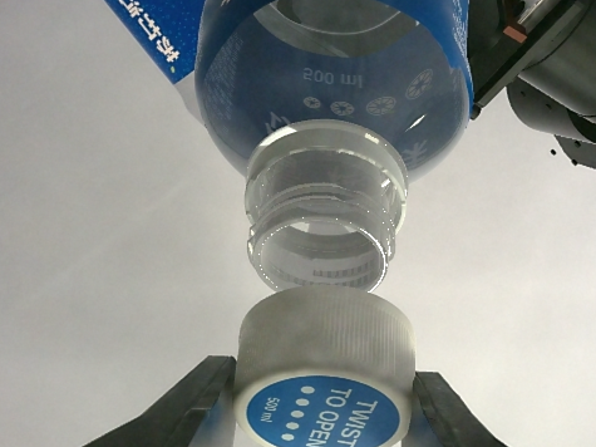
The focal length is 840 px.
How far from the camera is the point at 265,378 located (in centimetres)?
12.8

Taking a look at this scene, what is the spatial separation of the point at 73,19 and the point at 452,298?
16.45 inches

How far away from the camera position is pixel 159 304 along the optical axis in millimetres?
809

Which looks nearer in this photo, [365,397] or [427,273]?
[365,397]

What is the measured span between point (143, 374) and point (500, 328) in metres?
0.355

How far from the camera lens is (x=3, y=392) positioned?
0.860m

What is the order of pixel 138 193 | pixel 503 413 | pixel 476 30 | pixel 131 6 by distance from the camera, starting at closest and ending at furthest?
pixel 476 30, pixel 131 6, pixel 138 193, pixel 503 413

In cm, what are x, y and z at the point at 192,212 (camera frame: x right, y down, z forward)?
(-9.6, -1.0, 77.0)

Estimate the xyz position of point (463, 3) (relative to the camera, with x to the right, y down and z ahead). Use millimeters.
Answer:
(38, -50, 190)

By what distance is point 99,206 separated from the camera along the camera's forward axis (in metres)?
0.774

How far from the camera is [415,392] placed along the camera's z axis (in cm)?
12.8

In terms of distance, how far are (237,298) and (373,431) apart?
0.669m

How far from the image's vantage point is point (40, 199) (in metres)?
0.775

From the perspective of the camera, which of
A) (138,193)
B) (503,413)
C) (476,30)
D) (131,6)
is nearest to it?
(476,30)

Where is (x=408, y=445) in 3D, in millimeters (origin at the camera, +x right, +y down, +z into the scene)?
(18, 36, 135)

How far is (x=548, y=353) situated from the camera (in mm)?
803

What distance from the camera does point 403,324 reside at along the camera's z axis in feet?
0.449

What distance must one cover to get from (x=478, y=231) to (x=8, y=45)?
1.444 feet

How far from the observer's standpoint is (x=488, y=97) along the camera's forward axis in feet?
0.900

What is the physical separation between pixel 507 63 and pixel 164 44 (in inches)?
8.71

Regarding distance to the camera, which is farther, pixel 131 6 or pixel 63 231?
pixel 63 231

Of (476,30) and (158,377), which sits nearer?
(476,30)

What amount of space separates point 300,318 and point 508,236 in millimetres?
657
